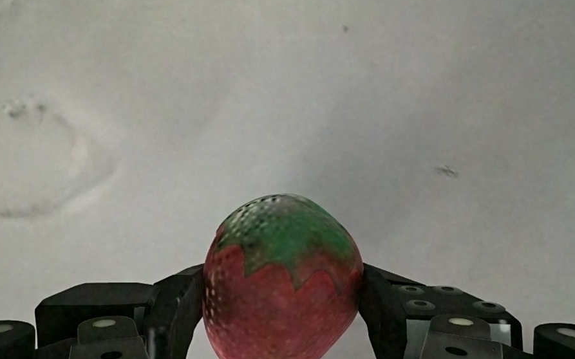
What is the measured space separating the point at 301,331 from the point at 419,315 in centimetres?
4.0

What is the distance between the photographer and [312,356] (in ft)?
0.522

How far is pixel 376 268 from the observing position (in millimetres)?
174

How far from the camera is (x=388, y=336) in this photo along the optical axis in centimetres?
12.3

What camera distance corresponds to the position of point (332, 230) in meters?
0.154

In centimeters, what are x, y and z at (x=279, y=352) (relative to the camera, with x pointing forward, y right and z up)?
(15.2, -0.2, -4.9)

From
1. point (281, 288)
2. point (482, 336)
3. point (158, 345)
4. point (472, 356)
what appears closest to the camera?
point (472, 356)

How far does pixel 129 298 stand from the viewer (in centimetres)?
11.9

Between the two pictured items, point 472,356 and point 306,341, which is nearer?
point 472,356

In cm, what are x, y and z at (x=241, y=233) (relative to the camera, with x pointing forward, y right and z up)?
(15.3, -1.3, -1.5)

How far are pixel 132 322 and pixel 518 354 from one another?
0.074m

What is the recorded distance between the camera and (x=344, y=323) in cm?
15.8

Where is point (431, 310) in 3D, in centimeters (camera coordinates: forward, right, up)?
(12.4, 3.3, -3.0)

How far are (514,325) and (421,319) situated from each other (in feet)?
0.066

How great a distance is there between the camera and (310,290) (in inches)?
5.75

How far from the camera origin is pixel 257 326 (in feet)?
0.486

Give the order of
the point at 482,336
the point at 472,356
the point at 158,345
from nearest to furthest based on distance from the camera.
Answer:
the point at 472,356 → the point at 482,336 → the point at 158,345

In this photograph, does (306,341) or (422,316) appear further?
(306,341)

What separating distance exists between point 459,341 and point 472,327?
0.024 meters

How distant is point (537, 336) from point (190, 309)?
82 millimetres

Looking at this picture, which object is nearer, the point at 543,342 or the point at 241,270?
the point at 543,342

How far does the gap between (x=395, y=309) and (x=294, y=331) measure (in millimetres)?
36

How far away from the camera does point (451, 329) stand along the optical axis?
94 mm
